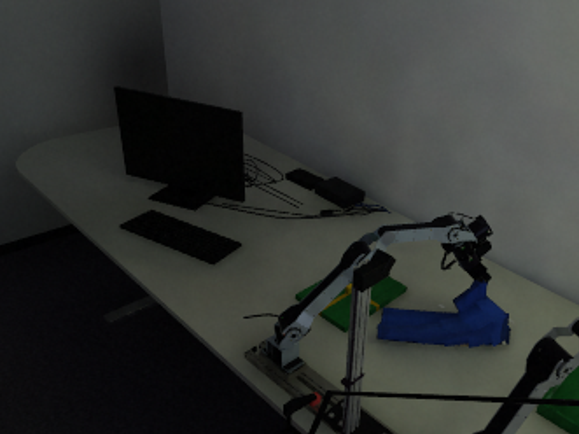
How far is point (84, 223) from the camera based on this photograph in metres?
2.25

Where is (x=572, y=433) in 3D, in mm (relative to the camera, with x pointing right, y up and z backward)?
(720, -551, -1295)

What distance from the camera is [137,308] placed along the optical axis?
9.638 ft

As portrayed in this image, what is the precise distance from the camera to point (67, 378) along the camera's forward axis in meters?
2.60

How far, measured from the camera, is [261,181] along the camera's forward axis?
2565 millimetres

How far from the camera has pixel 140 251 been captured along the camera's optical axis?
6.825 feet

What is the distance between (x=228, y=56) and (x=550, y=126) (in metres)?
1.83

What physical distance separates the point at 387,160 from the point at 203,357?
4.051 ft

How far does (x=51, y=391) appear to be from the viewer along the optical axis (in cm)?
254.5

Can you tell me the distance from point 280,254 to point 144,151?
2.529ft

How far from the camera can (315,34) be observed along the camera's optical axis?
237.2cm

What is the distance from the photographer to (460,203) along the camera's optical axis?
2016 millimetres

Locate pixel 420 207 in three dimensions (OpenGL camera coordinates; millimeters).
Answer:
(548, 43, -2193)

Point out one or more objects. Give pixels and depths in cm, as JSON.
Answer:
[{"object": "monitor", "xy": [210, 151], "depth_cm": 225.2}, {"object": "black keyboard", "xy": [163, 230], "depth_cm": 216.6}]
